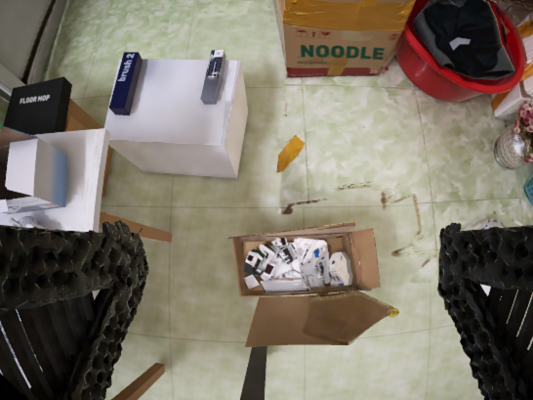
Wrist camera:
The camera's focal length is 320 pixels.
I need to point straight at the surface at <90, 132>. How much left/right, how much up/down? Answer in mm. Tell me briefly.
About 267 millimetres to the left and 22 millimetres up.

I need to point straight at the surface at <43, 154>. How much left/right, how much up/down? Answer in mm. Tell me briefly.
About 297 millimetres to the left and 3 millimetres up.

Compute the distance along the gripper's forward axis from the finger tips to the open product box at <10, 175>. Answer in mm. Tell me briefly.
214 millimetres along the approach axis.

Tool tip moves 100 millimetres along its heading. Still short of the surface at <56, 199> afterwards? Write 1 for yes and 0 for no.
1

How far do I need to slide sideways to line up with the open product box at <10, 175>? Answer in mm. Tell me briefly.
Something like 328 millimetres to the left.

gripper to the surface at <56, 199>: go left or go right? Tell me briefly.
Left, no doubt.

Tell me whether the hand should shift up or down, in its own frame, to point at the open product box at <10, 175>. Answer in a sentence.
To aim directly at the open product box at <10, 175>, the end effector must shift, in its own frame, down.

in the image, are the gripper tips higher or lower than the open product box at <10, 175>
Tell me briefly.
The gripper tips are lower in the image.

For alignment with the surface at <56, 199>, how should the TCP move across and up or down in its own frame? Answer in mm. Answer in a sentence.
In the gripper's own frame, pointing the fingers straight at the surface at <56, 199> calls for a shift of 291 millimetres to the left and 58 millimetres down.

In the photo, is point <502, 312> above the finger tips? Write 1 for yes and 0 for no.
0.

